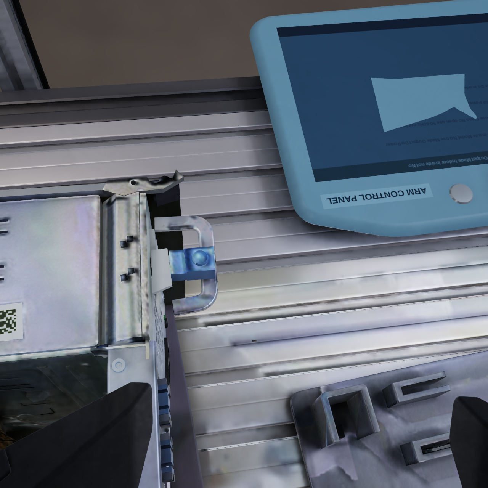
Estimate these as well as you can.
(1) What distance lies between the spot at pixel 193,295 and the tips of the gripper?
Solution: About 29 centimetres.
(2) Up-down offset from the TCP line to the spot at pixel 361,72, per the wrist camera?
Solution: 9 centimetres up.
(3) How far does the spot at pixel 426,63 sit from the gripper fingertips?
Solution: About 43 centimetres.
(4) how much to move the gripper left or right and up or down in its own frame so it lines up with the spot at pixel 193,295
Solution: 6 centimetres left / 7 centimetres down.
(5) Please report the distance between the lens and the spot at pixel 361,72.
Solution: About 45 centimetres.
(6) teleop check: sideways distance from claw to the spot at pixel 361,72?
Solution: 6 centimetres right.
